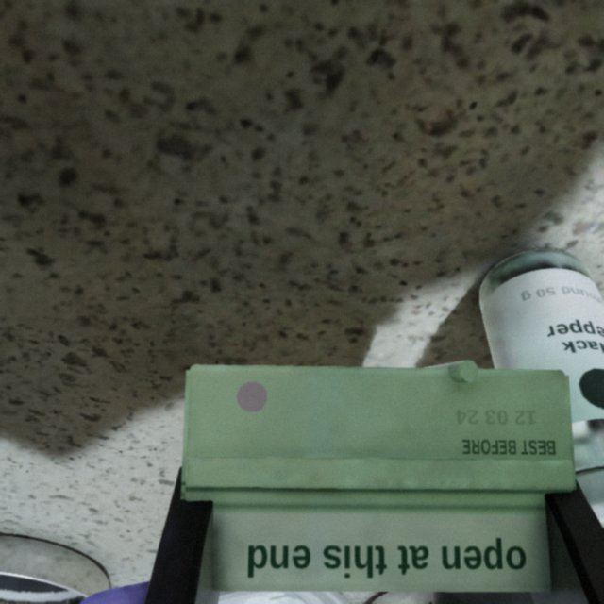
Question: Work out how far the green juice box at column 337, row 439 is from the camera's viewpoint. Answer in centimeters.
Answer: 11.8 centimeters

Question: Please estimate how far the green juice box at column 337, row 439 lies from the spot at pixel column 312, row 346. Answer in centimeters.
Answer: 17.7 centimeters

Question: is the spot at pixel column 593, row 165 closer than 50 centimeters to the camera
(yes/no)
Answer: Yes

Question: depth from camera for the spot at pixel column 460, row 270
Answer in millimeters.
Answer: 262 millimeters

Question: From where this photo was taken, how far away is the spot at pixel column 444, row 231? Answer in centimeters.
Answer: 24.8 centimeters

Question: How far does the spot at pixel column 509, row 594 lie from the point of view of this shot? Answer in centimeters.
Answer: 39.7 centimeters

